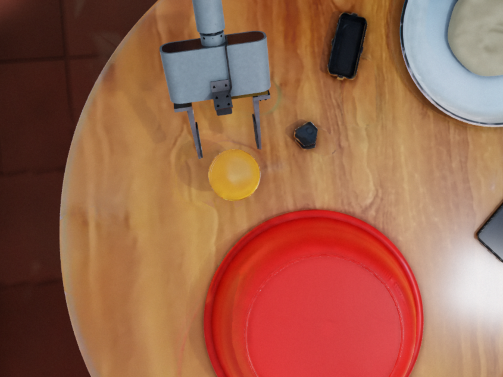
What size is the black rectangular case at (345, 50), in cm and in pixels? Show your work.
Real size: about 12.3 cm
Endpoints: (338, 79), (355, 13)
Apparent size = sqrt((355 - 338)^2 + (79 - 13)^2) = 68 px
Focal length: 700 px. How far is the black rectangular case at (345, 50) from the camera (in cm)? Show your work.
Distance from the camera = focal length * real size / apparent size = 700 * 12.3 / 68 = 126.6 cm
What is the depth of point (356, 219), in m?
1.257
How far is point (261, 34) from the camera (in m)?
1.052
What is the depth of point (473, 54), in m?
1.246
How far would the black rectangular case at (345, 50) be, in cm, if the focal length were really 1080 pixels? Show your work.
Distance from the camera = focal length * real size / apparent size = 1080 * 12.3 / 68 = 195.4 cm
